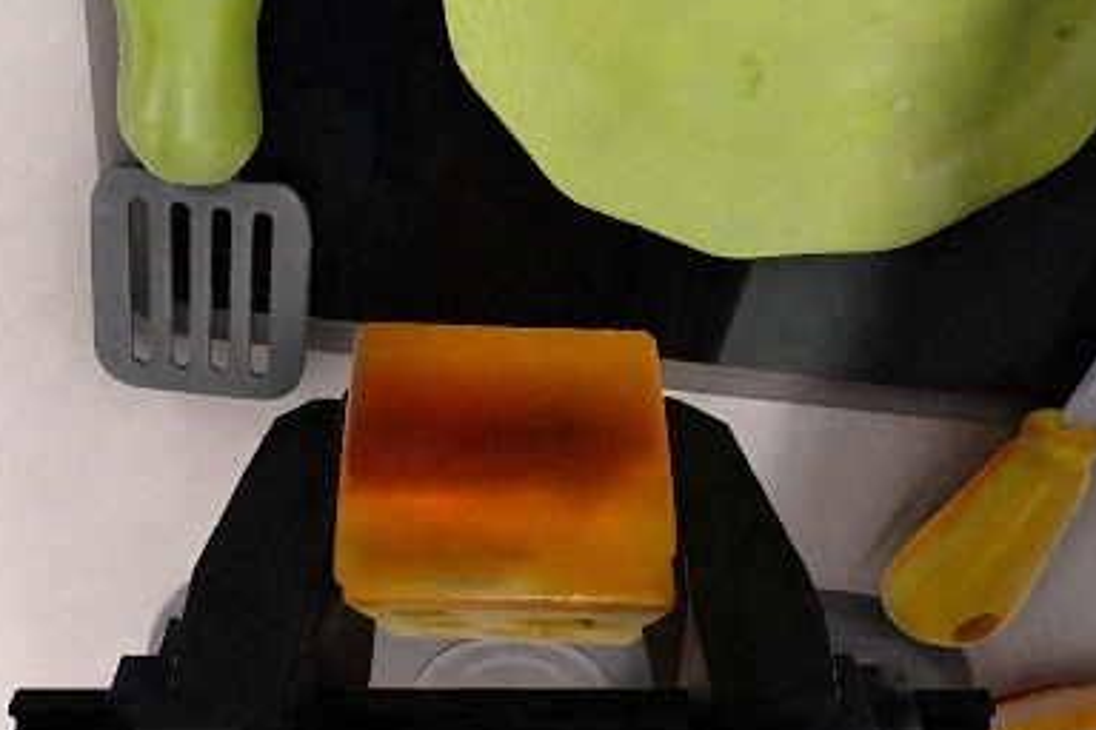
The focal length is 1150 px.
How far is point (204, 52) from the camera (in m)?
0.145
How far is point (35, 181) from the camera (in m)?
0.180
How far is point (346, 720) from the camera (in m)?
0.116
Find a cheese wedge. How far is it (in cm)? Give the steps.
Location: (489, 483)
Edge pixels: (340, 477), (673, 489)
Apparent size = sqrt((673 - 340)^2 + (489 - 477)^2) = 333 px
True size ≈ 3.6 cm
Depth = focal length * true size / apparent size = 1150 * 3.6 / 333 = 12.4 cm
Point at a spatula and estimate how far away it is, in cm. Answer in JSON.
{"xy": [166, 64], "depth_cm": 14.5}
